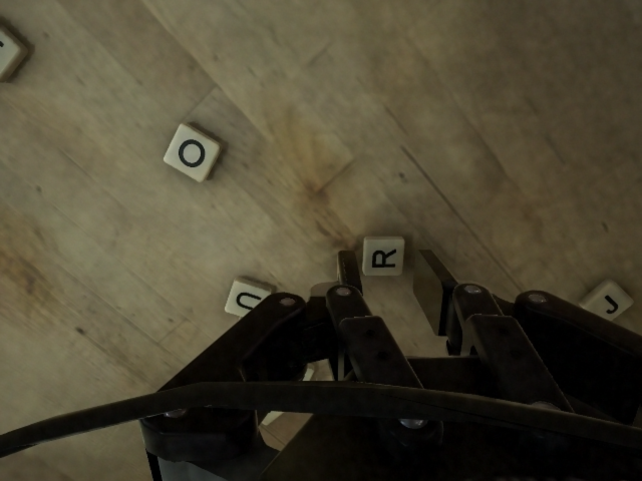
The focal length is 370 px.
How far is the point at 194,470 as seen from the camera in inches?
2.99

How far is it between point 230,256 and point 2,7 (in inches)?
5.13

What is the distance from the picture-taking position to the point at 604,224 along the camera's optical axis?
179 mm

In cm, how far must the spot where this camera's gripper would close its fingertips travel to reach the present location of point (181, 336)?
11.1

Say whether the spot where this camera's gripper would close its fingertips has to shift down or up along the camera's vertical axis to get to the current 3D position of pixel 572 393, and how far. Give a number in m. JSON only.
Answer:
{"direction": "down", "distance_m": 0.031}

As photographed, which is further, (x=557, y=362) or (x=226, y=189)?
(x=226, y=189)

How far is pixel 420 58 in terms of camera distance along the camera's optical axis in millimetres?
152

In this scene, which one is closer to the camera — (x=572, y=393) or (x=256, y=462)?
(x=256, y=462)

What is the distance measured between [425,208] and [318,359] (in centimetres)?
8.9

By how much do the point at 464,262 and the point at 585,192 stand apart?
0.062 m

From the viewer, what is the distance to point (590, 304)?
188mm

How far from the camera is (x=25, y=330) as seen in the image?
19.5cm

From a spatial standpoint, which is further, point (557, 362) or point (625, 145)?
point (625, 145)

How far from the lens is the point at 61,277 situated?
184 mm

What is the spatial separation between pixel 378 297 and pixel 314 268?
37 mm

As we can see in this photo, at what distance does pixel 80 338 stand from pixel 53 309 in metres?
0.020

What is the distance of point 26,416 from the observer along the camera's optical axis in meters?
0.215

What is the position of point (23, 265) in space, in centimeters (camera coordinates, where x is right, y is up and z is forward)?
(-14.4, -1.2, 18.2)

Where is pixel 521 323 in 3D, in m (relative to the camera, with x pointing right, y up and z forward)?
(0.063, -0.026, 0.118)

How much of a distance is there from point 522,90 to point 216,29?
5.02 inches

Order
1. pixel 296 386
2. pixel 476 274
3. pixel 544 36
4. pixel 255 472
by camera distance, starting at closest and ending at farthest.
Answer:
pixel 296 386 < pixel 255 472 < pixel 544 36 < pixel 476 274

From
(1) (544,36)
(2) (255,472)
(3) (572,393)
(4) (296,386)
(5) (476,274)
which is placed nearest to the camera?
(4) (296,386)

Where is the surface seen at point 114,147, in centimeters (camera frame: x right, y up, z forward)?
(-9.0, 4.0, 16.3)

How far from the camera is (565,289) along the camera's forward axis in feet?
0.626

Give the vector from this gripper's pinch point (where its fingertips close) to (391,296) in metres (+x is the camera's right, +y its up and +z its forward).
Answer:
(0.008, -0.015, 0.019)

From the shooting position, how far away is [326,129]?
16.1cm

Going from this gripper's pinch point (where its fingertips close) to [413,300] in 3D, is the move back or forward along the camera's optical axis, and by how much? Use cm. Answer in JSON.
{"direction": "forward", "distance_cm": 2.0}
